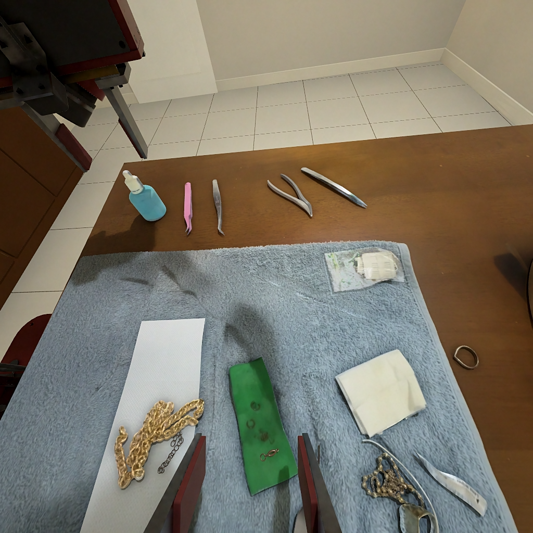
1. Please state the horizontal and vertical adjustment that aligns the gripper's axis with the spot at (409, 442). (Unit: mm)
Right: 119 millimeters; down: 18 millimeters.
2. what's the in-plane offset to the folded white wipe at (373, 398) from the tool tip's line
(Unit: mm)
Right: 97 millimeters; up: 10 millimeters.
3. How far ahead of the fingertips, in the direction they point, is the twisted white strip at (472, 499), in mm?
15 millimeters.
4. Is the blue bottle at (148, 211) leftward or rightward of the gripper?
Left.
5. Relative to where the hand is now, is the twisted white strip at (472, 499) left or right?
Right.
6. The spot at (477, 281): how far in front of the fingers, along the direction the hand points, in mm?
95 millimeters.
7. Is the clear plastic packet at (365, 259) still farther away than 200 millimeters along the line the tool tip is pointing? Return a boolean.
False
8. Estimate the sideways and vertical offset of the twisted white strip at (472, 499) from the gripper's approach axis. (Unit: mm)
Right: 148 millimeters; down: 40 millimeters.
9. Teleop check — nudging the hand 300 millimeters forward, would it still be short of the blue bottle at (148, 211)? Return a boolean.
False
